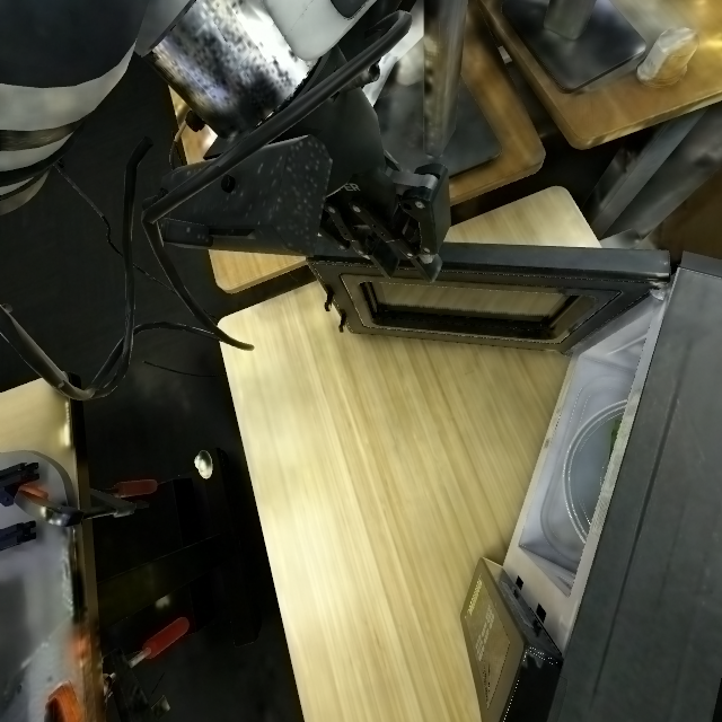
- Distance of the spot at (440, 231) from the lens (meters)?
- 0.248 m
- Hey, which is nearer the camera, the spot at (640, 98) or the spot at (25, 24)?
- the spot at (25, 24)
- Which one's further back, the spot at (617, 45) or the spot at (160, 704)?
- the spot at (617, 45)
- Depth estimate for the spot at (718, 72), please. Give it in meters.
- 0.541 m
